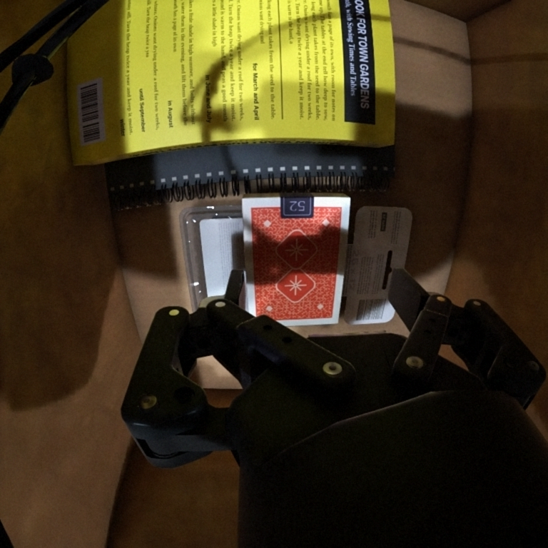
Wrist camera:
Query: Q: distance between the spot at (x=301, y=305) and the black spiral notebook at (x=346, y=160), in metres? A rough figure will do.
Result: 0.11
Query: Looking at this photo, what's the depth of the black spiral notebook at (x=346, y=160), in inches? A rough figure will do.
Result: 7
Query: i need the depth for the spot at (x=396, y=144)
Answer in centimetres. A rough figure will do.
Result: 19
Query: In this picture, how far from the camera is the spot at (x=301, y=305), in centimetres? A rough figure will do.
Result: 20
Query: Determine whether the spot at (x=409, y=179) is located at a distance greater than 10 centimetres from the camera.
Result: yes
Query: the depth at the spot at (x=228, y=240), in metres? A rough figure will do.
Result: 0.20
